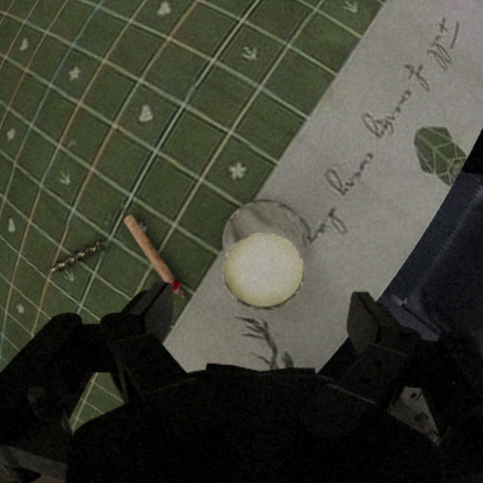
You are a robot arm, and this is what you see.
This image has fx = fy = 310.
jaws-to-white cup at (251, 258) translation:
1 centimeter left, 1 centimeter up, 5 centimeters forward
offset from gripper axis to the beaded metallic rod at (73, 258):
19 centimeters left, 2 centimeters down
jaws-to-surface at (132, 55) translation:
12 centimeters left, 17 centimeters up, 13 centimeters forward
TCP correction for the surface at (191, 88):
6 centimeters left, 13 centimeters up
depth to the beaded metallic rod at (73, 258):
28 centimeters
